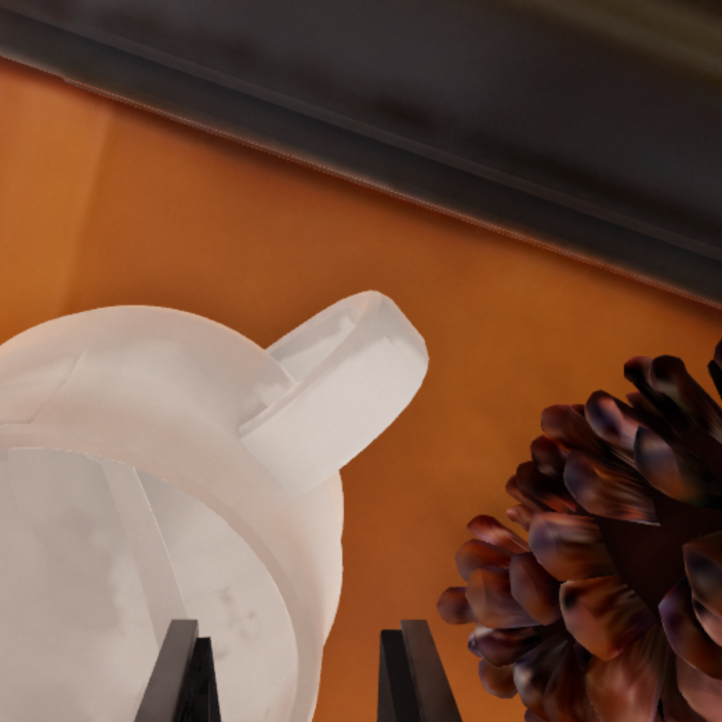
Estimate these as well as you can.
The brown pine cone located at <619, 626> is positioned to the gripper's right.
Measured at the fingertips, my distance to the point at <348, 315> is 2.5 inches.
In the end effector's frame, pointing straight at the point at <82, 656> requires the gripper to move down.
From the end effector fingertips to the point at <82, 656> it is 3.0 inches.
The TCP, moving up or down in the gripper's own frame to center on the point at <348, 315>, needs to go 1.8 inches up.
